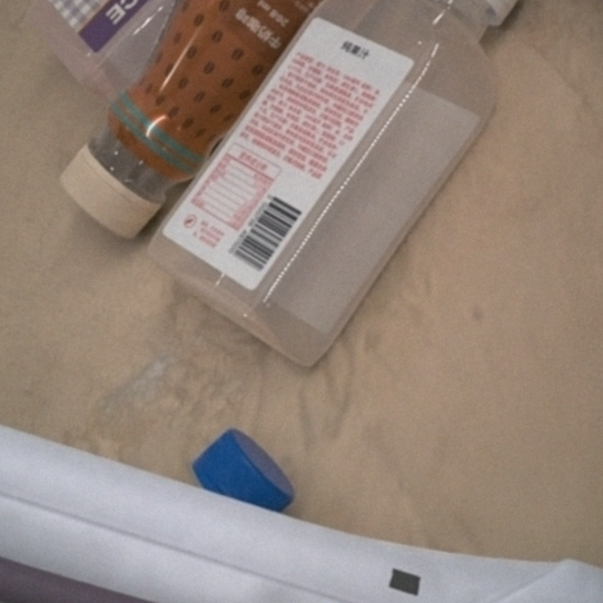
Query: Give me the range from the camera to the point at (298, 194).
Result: Approx. 0.613 meters.
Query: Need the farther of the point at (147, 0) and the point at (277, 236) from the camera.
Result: The point at (147, 0).
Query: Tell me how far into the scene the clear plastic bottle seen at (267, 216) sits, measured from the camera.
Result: Approx. 0.616 meters.
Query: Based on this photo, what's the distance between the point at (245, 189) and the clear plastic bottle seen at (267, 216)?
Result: Approx. 0.017 meters.
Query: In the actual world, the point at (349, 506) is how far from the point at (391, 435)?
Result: Approx. 0.026 meters.
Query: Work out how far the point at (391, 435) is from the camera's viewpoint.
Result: Approx. 0.600 meters.
